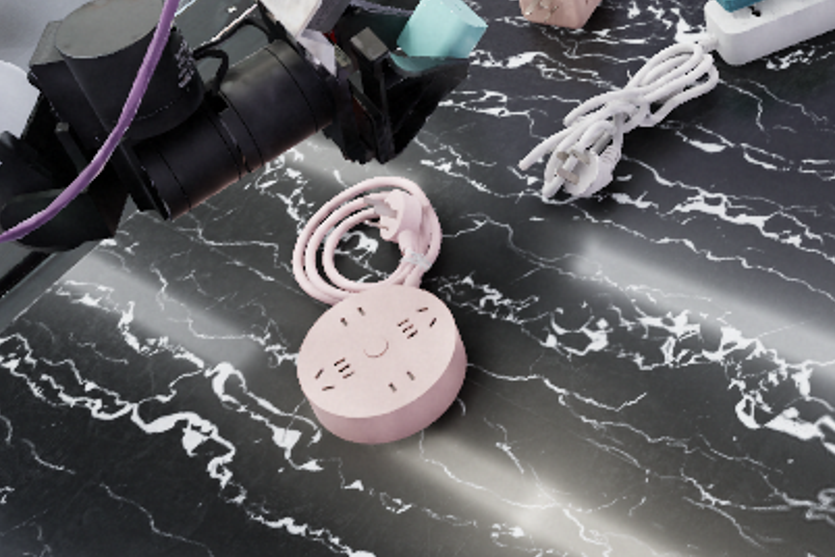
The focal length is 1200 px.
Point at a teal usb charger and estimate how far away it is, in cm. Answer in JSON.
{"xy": [439, 36], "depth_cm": 73.9}
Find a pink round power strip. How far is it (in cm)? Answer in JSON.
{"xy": [368, 362], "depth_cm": 72.9}
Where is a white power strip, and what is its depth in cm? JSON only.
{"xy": [757, 32], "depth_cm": 89.9}
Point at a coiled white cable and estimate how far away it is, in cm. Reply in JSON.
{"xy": [595, 167], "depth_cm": 81.5}
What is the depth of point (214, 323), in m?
0.817
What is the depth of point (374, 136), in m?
0.702
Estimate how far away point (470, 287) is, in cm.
79.9
